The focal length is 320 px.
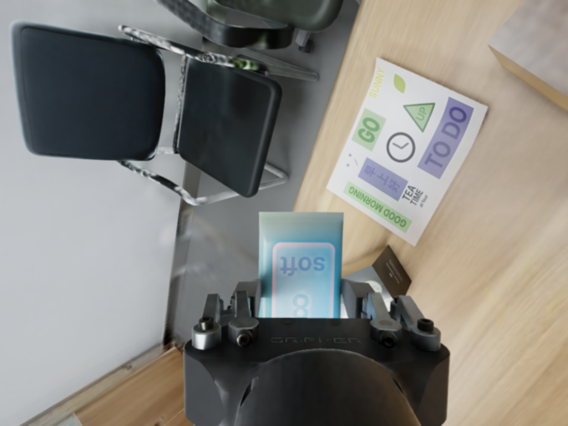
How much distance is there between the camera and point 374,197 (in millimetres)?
449

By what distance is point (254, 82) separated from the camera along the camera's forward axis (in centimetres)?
99.3

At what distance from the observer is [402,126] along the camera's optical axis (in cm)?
40.4

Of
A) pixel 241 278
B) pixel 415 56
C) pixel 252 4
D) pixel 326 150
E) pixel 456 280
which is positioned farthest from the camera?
pixel 241 278

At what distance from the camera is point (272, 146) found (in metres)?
1.496

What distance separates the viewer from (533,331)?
0.376 meters

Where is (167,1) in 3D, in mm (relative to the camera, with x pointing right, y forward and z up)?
(-278, 774, 505)

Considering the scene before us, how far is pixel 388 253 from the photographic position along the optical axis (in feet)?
1.445

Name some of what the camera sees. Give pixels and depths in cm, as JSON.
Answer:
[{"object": "white printed paper sheet", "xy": [413, 112], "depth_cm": 39.3}, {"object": "visitor chair", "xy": [59, 116], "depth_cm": 96.7}]

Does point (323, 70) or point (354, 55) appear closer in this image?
point (354, 55)

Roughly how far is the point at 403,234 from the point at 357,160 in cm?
12.0

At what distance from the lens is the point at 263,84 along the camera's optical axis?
3.203 ft

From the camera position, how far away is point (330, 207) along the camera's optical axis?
0.496 meters

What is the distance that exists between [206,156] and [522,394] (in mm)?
1080

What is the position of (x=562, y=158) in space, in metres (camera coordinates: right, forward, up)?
(0.279, 0.325, 0.054)

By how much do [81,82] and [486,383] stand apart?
1.178m

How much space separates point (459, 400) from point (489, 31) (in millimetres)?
464

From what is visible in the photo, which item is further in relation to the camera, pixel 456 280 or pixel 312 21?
pixel 312 21
